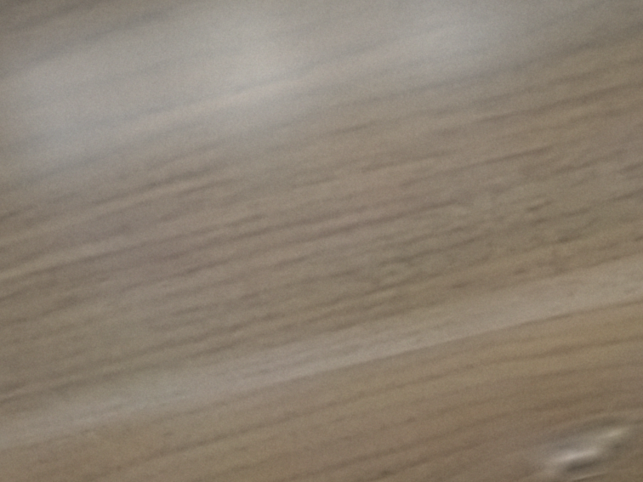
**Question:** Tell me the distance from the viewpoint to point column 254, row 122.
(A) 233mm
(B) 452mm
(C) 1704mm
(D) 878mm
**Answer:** A

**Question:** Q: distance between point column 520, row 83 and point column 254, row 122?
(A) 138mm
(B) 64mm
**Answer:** B

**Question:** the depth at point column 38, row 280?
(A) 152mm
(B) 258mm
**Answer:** B

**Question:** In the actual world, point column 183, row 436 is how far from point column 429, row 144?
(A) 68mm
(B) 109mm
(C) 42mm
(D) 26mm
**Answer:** B

